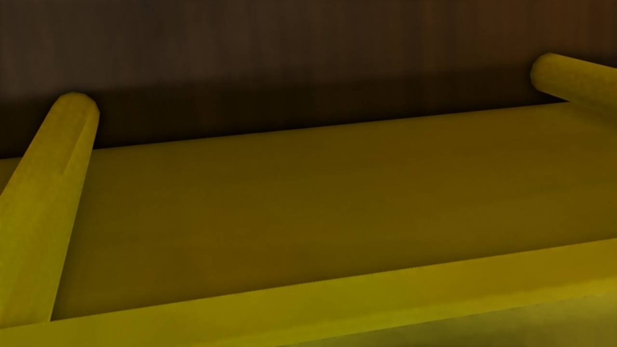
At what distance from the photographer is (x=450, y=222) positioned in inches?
2.82

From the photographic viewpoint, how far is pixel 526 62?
124mm

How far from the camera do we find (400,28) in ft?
0.381

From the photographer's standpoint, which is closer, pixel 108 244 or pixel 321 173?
pixel 108 244

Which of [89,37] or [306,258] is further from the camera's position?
[89,37]

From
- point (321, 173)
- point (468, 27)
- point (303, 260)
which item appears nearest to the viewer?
point (303, 260)

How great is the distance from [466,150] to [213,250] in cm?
4.7

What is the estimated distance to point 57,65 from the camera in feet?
0.343

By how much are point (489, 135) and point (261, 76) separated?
0.129ft

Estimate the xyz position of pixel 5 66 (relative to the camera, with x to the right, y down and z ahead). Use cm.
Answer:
(-4.7, -1.7, 10.3)

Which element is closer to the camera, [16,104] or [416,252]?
[416,252]

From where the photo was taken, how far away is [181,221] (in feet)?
0.247

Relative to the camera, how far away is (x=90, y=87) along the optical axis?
0.107 metres

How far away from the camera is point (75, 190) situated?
2.79 inches

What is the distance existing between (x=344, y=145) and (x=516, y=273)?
0.205 feet

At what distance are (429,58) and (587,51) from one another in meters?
0.033

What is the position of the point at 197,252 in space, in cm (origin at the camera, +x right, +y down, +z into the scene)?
(-1.1, 0.8, 6.7)

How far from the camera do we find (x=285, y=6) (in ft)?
0.361

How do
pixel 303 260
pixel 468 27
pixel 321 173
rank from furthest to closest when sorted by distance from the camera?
pixel 468 27 > pixel 321 173 > pixel 303 260

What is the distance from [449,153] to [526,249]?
0.034m

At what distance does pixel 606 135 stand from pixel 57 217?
0.267ft

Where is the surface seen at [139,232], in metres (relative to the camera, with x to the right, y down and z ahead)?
(-0.019, 0.006, 0.073)

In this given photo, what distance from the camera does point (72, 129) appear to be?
0.086m
